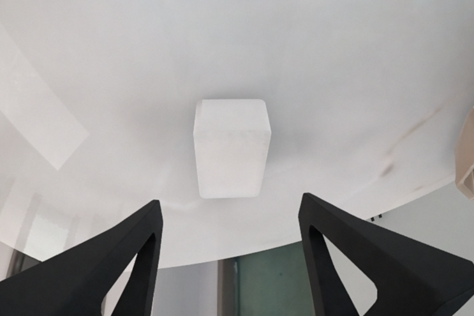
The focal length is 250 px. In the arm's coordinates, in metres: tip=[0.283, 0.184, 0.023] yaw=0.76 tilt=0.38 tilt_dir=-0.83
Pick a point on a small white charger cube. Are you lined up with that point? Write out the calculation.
Small white charger cube: at (245, 135)
Where the gripper would land: (230, 171)
Error right in the image ≈ 0.005 m
Error up in the image ≈ 0.024 m
Image right, in the arm's axes = (cos(yaw), sin(yaw)) = (cos(0.76), sin(0.76)) = (0.725, 0.689)
Image up, in the arm's axes = (-sin(yaw), cos(yaw)) = (-0.689, 0.725)
Move = error right × image right + error up × image up = 0.005 × (0.725, 0.689) + 0.024 × (-0.689, 0.725) = (-0.013, 0.021) m
Target = tip + move = (0.283, 0.184) + (-0.013, 0.021) = (0.270, 0.205) m
Length of the move = √((-0.013)² + 0.021²) = 0.025 m
Lined up (within 0.02 m)? 0.025 ≥ 0.02, so no
